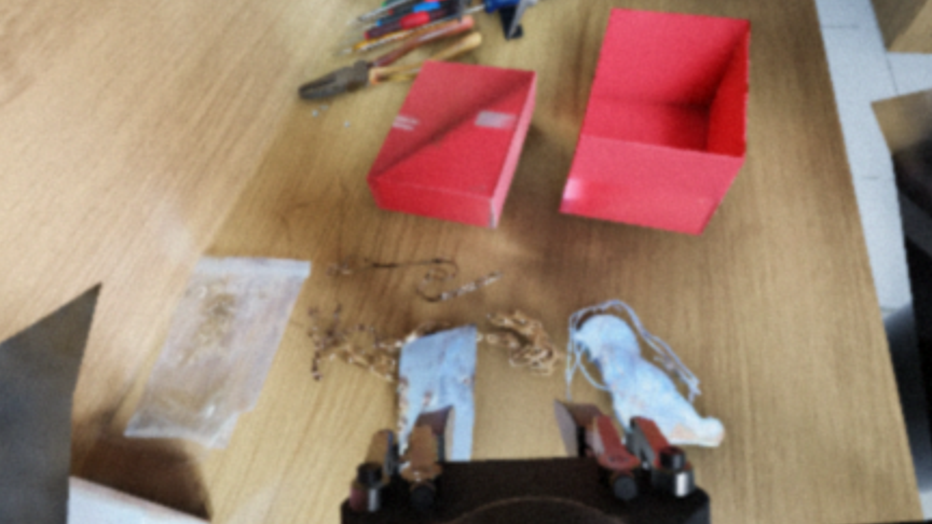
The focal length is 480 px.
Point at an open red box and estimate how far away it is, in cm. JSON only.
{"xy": [646, 80], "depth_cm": 38.2}
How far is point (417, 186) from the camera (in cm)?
33.4
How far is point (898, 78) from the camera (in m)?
1.349
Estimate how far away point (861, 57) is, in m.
1.408
